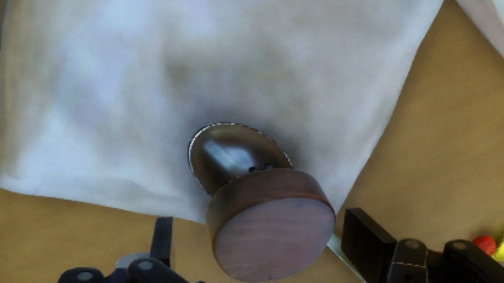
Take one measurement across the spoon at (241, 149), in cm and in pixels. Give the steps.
Actual size ≈ 3.5 cm
Edges: (190, 168), (272, 139)
Size in the image = sqrt((272 - 190)^2 + (168 - 139)^2) = 87 px
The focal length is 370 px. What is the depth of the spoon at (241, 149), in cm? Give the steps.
Depth = focal length * actual size / size in the image = 370 * 3.5 / 87 = 14.9 cm
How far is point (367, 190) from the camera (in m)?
0.180
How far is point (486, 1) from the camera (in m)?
0.108
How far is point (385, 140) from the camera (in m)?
0.166
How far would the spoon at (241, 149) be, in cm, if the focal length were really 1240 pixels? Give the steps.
Depth = focal length * actual size / size in the image = 1240 * 3.5 / 87 = 49.9 cm
